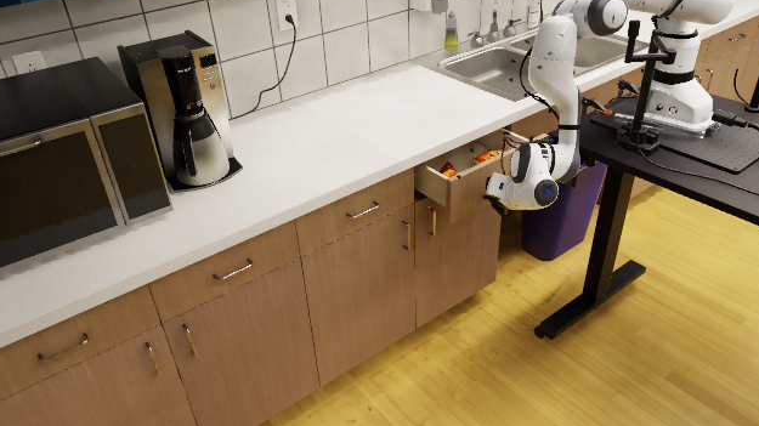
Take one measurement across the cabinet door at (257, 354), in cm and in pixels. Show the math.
Real size ≈ 41.9 cm
Edge pixels: (183, 389), (310, 330)
Apparent size = √((310 - 183)² + (389 - 330)²) = 140 px
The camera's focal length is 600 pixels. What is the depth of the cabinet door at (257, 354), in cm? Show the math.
Distance from the camera = focal length · real size / apparent size = 600 · 41.9 / 140 = 179.6 cm
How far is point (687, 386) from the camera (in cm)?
211.4
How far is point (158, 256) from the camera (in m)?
1.46
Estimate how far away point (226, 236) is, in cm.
151.4
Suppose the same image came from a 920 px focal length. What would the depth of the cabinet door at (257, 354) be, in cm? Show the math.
Distance from the camera = focal length · real size / apparent size = 920 · 41.9 / 140 = 275.3 cm
